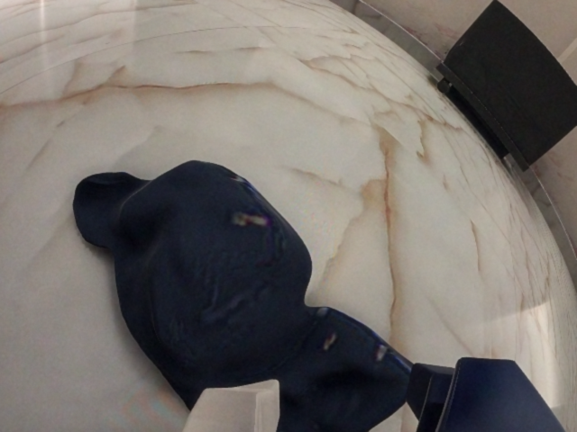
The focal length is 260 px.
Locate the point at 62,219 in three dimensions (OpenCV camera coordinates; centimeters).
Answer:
(-11.9, 0.2, 9.9)

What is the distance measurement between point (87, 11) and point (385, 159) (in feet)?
1.491

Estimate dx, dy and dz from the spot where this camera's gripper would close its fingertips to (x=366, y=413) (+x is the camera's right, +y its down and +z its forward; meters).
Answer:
(0.024, 0.044, 0.033)

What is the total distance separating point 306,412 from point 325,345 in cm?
3.7

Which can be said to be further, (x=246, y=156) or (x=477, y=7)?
(x=477, y=7)

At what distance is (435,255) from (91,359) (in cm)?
27.0

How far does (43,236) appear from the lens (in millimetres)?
90

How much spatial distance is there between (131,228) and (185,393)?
7.4 centimetres

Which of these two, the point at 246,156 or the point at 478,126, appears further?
the point at 478,126

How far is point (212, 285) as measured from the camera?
3.17 inches

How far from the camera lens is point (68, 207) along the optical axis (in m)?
0.103

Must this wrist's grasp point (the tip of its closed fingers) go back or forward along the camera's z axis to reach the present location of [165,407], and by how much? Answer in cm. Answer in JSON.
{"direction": "forward", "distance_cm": 2.2}

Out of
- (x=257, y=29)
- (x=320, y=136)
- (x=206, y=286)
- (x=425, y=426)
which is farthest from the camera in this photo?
(x=257, y=29)

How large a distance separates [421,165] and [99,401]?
1.253 feet

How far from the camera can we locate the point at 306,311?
0.125 m

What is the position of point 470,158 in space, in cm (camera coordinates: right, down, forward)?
(42.0, -13.2, 48.3)

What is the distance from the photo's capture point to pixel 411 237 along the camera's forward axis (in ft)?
0.704

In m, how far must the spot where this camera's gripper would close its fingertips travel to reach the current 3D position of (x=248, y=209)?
0.071

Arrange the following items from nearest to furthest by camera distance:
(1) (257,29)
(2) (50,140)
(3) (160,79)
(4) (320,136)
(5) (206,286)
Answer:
1. (5) (206,286)
2. (2) (50,140)
3. (3) (160,79)
4. (4) (320,136)
5. (1) (257,29)

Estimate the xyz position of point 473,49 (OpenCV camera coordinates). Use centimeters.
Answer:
(68.5, -61.9, 63.3)

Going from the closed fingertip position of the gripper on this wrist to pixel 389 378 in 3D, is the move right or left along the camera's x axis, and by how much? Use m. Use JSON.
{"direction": "right", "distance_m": 0.035}

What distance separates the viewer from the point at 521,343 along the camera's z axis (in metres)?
0.232

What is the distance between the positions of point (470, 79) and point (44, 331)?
1.163 metres

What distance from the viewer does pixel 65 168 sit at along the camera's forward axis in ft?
0.364

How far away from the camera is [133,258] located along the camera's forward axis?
0.096m

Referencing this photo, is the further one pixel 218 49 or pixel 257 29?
pixel 257 29

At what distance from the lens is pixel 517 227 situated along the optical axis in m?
0.463
